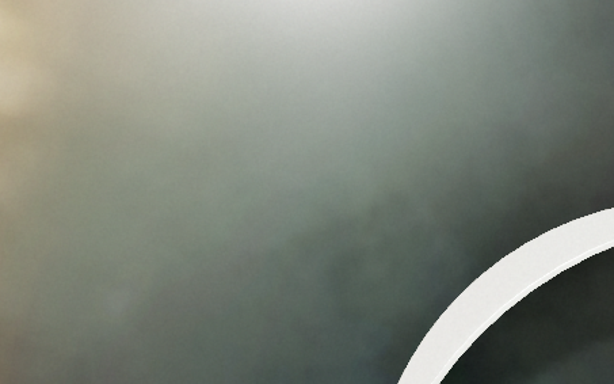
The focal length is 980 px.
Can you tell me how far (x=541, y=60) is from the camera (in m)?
0.173

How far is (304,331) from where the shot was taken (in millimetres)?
179

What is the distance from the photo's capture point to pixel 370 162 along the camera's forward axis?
0.580 ft

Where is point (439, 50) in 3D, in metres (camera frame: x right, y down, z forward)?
(0.024, -0.025, 0.175)

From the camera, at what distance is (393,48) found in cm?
17.6

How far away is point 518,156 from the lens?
0.174 m

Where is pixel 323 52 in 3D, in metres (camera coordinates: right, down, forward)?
(0.003, -0.025, 0.177)

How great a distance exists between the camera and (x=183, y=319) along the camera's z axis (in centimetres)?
18.1

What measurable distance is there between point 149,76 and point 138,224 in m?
0.027

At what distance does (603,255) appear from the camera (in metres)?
0.173

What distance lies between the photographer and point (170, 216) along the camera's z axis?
18.1cm

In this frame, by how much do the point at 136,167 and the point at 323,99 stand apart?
36 mm

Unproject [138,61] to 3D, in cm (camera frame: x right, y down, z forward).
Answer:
(-3.0, -2.3, 18.1)

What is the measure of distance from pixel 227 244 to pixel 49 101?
0.135ft

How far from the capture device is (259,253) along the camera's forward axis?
0.588 feet
